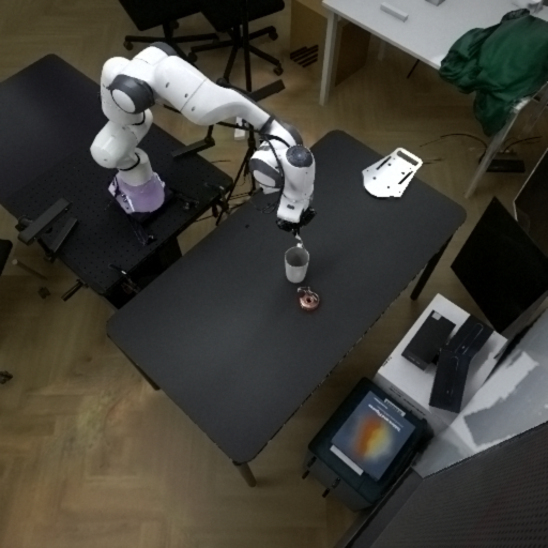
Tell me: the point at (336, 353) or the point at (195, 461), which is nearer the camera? the point at (336, 353)
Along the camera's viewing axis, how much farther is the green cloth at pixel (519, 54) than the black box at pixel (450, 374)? about 1.7 feet
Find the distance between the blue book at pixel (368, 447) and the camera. about 5.7 feet
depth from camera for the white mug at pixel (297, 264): about 5.9 feet
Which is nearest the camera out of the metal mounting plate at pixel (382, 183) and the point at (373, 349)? the metal mounting plate at pixel (382, 183)
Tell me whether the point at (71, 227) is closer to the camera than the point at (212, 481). yes
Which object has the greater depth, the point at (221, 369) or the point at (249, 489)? the point at (249, 489)
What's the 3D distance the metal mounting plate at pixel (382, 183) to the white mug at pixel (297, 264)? about 1.7 feet
